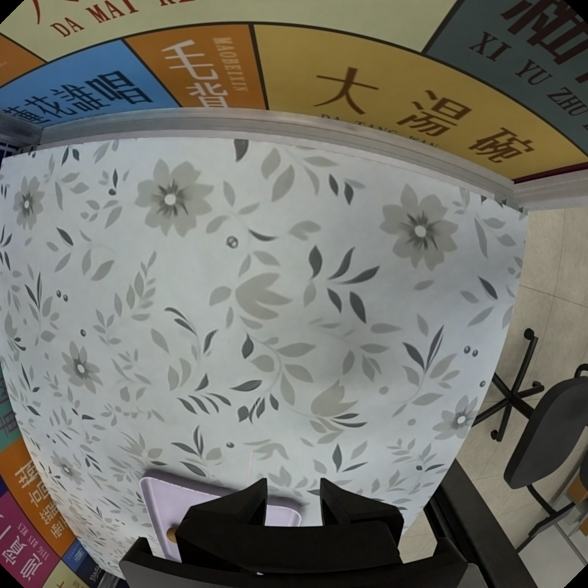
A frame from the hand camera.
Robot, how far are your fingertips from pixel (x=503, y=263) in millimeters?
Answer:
276 mm
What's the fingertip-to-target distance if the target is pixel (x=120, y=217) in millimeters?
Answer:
267 mm
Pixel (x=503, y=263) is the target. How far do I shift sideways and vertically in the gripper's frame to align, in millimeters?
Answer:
217 mm right, 155 mm up
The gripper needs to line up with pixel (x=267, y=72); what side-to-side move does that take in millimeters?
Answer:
22 mm left
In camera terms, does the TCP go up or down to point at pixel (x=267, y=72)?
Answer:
up
